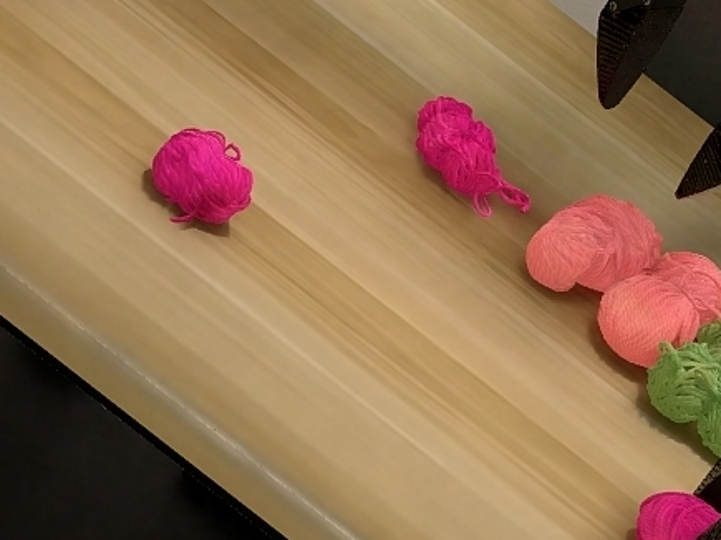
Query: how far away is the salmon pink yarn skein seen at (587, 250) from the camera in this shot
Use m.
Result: Roughly 2.22 metres
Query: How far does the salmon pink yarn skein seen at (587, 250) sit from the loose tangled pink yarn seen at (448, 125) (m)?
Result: Roughly 0.11 metres
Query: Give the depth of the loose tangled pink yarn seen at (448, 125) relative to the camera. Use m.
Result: Roughly 2.27 metres
